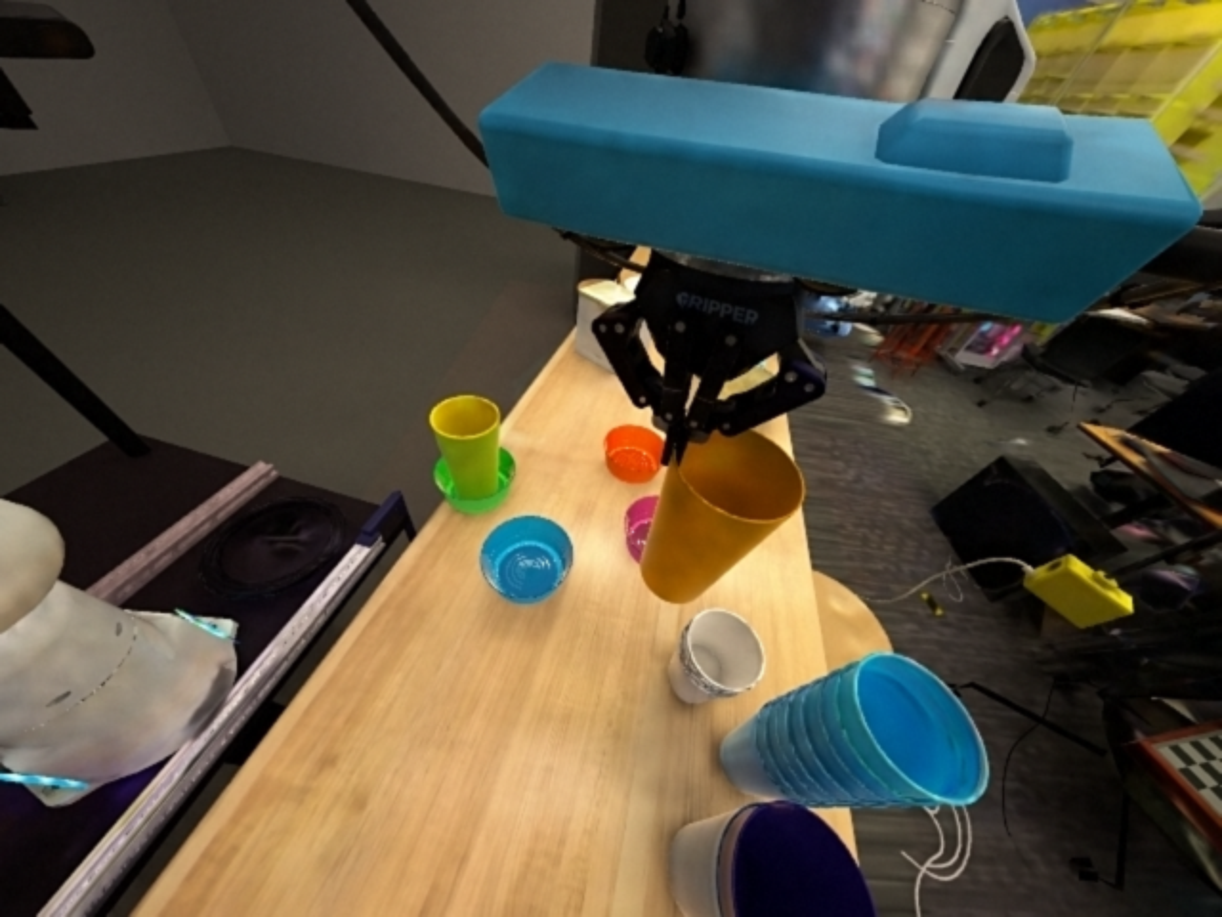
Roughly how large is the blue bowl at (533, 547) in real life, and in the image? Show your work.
Actual span ≈ 11.7 cm
Edges: (497, 527), (557, 587)
Span in pixels = sqrt((557 - 497)^2 + (587 - 527)^2) = 85 px
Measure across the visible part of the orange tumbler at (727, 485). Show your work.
Actual span ≈ 15.3 cm
Edges: (639, 563), (776, 443)
Span in pixels = sqrt((776 - 639)^2 + (563 - 443)^2) = 182 px
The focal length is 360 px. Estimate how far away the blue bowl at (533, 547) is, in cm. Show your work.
Depth = focal length * actual span / span in pixels = 360 * 11.7 / 85 = 49.6 cm
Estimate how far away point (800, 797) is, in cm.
28.2
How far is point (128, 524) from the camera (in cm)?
57.4
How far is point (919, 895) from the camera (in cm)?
102.6
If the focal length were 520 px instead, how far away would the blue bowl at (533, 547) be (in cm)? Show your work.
Depth = focal length * actual span / span in pixels = 520 * 11.7 / 85 = 71.6 cm
